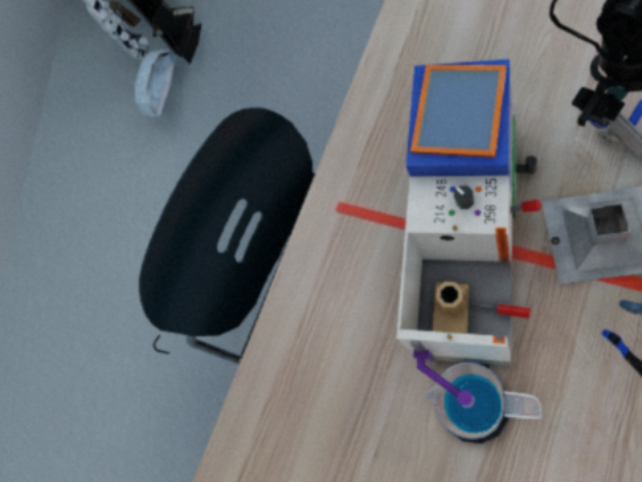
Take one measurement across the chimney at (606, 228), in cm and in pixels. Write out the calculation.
Physical span ≈ 13.3 cm
Edges: (601, 192), (614, 276)
Span in pixels = √((614 - 601)² + (276 - 192)²) = 85 px
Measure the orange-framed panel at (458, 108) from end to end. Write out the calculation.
Physical span ≈ 11.1 cm
Edges: (419, 104), (500, 114)
Span in pixels = √((500 - 419)² + (114 - 104)²) = 82 px
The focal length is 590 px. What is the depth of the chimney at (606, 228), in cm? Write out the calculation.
Distance = focal length × physical span / span in pixels = 590 × 13.3 / 85 = 92.3 cm
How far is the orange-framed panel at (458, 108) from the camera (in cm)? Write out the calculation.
Distance = focal length × physical span / span in pixels = 590 × 11.1 / 82 = 79.9 cm
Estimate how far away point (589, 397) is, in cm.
80.9
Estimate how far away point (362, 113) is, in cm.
110.1
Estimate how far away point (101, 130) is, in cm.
230.6
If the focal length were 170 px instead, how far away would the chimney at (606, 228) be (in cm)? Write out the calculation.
Distance = focal length × physical span / span in pixels = 170 × 13.3 / 85 = 26.6 cm
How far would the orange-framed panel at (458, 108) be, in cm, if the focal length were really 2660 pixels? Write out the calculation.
Distance = focal length × physical span / span in pixels = 2660 × 11.1 / 82 = 360.1 cm
